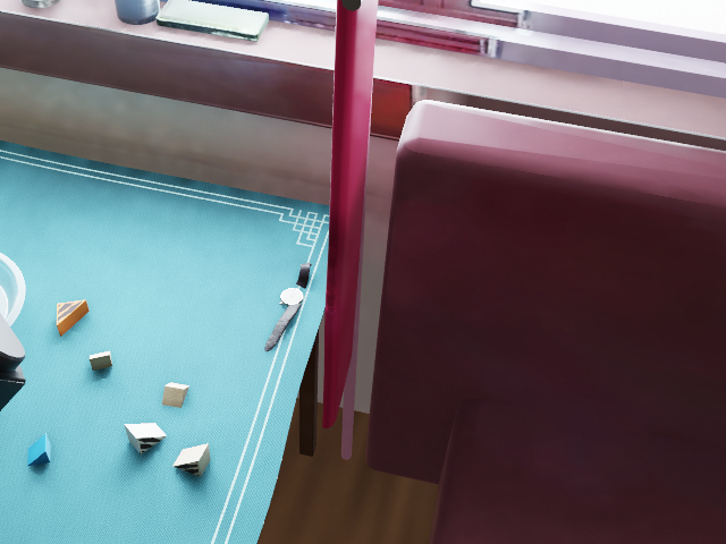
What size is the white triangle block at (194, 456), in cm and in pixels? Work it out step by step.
True size ≈ 3.8 cm
Endpoints: (187, 471), (200, 445)
Apparent size = √((200 − 187)² + (471 − 445)²) = 29 px
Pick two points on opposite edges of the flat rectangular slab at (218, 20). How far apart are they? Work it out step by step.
True size ≈ 17.1 cm
Endpoints: (161, 11), (265, 28)
Apparent size = √((265 − 161)² + (28 − 11)²) = 105 px
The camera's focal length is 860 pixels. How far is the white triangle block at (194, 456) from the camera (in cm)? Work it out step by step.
Depth = focal length × true size / apparent size = 860 × 3.8 / 29 = 112.7 cm
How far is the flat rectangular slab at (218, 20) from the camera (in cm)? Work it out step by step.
Depth = focal length × true size / apparent size = 860 × 17.1 / 105 = 140.1 cm
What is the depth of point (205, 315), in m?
1.283
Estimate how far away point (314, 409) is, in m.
1.796
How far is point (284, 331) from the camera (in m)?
1.261
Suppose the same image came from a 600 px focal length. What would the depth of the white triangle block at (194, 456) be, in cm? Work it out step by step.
Depth = focal length × true size / apparent size = 600 × 3.8 / 29 = 78.6 cm
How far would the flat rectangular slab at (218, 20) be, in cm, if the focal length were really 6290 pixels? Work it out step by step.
Depth = focal length × true size / apparent size = 6290 × 17.1 / 105 = 1024.4 cm
